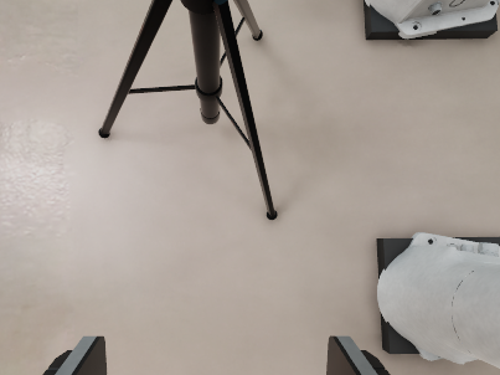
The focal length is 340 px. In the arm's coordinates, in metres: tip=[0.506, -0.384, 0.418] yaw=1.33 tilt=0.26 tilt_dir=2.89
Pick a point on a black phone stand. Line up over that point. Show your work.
Black phone stand: at (209, 19)
Where the gripper would land: (217, 269)
Gap right in the picture ≈ -0.006 m
Gap up in the picture ≈ 0.215 m
Picture right, in the arm's axes = (cos(yaw), sin(yaw)) = (cos(1.33), sin(1.33)) = (0.238, 0.971)
Picture up, in the arm's axes = (-sin(yaw), cos(yaw)) = (-0.971, 0.238)
Move = gap right * picture right + gap up * picture up = -0.006 * (0.238, 0.971) + 0.215 * (-0.971, 0.238) = (-0.210, 0.045) m
Goal = tip + move = (0.506, -0.384) + (-0.210, 0.045) = (0.296, -0.339) m
Distance to move = sqrt((-0.210)^2 + 0.045^2) = 0.215 m
Lined up to begin with (within 0.02 m)? 0.215 >= 0.02, so no
